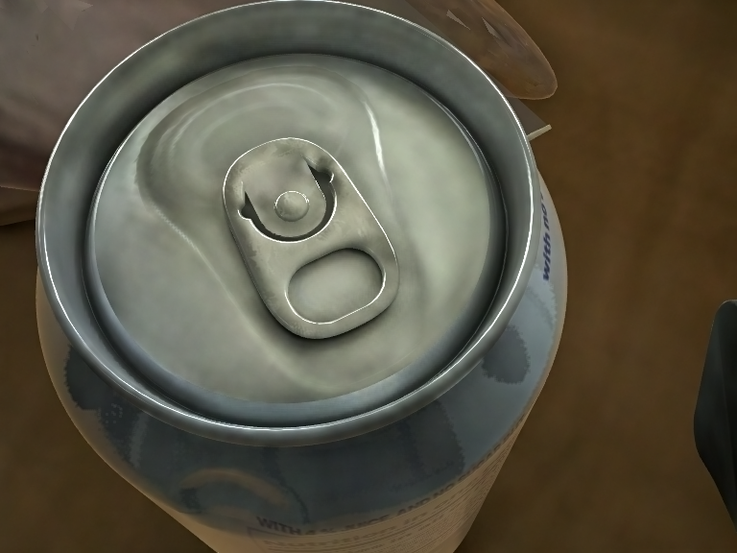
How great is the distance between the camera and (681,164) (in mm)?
235

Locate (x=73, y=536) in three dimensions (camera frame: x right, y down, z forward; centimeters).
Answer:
(-6.6, 5.8, 19.8)

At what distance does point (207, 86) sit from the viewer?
0.106 meters

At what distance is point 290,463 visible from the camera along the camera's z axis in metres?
0.089

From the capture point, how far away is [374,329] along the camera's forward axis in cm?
9.2

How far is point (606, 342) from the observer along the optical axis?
21.7 centimetres

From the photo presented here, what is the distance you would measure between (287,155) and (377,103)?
0.013 metres

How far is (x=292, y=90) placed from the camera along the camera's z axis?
0.105m

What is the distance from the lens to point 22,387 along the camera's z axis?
0.696 ft

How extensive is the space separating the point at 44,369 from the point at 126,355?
0.433 ft

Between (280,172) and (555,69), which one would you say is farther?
(555,69)

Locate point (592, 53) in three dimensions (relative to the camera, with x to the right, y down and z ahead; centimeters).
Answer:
(6.1, -6.1, 24.1)

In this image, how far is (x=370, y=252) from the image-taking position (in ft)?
0.308

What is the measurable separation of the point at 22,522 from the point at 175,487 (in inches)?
4.89

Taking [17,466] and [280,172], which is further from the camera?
[17,466]

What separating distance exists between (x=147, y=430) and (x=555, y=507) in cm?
13.2

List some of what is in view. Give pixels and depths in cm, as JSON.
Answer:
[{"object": "drink can", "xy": [404, 294], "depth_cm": 9.3}]

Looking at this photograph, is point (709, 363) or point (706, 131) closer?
point (709, 363)
